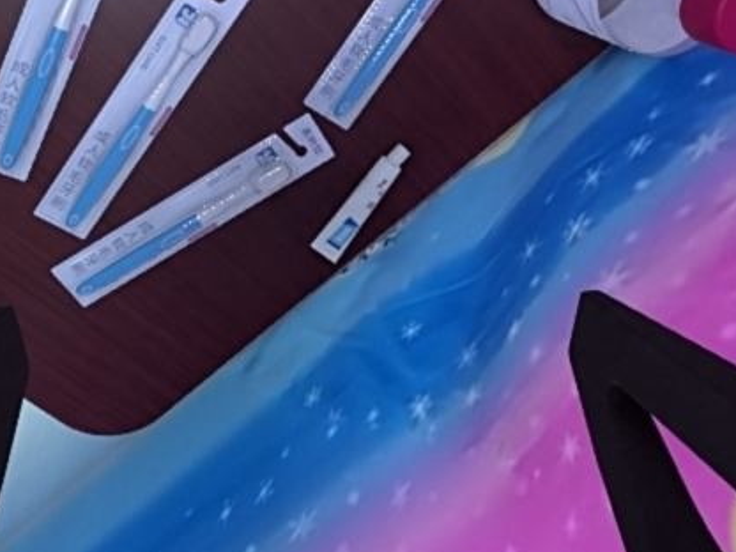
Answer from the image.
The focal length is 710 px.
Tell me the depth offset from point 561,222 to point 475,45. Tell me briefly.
Point 475,45 sits deeper in the scene than point 561,222, by 9.0 cm.
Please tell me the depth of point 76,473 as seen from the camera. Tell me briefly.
The range from the camera to point 76,473 is 65.5 cm.
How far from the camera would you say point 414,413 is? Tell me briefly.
Measured from the camera, point 414,413 is 43.2 cm away.
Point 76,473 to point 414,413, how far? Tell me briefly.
Straight-line distance, point 76,473 to point 414,413: 37.3 cm.
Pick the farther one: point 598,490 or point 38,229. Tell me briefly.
Between point 598,490 and point 38,229, the object deeper in the scene is point 38,229.
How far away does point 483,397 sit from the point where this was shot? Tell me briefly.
Along the camera's viewing axis, point 483,397 is 40.4 cm out.
